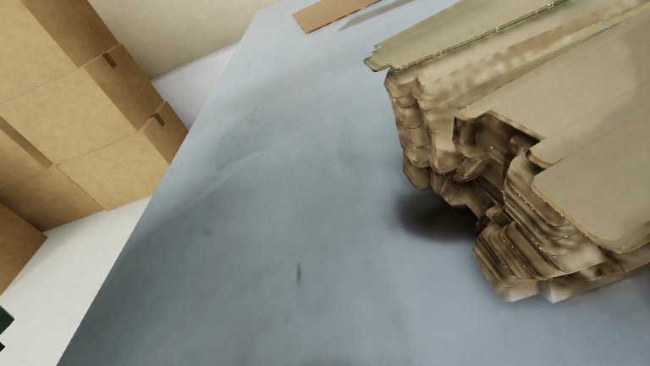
<question>Please tell me the depth of the surface at (448, 104) as seen from the camera.
[A] 6.4 inches [B] 12.7 inches [C] 3.2 inches [D] 25.2 inches</question>
<answer>A</answer>
<question>Which has the larger distance to the camera, the surface at (186, 179) or the surface at (284, 325)?
[A] the surface at (186, 179) [B] the surface at (284, 325)</question>
<answer>A</answer>
<question>What distance separates the surface at (567, 307) from the camera?
[A] 2.6 inches [B] 1.2 inches [C] 0.6 inches [D] 5.5 inches</question>
<answer>D</answer>
<question>From this vantage point, how far off is the surface at (190, 194)?
[A] 13.2 inches [B] 18.6 inches [C] 26.3 inches</question>
<answer>A</answer>
<question>Determine whether the surface at (319, 277) is located at a distance greater than 4 inches from the camera.
[A] Yes [B] No</question>
<answer>A</answer>
<question>What distance separates the surface at (334, 137) from the camera?
[A] 36.2 inches [B] 12.5 inches [C] 17.8 inches [D] 25.4 inches</question>
<answer>B</answer>
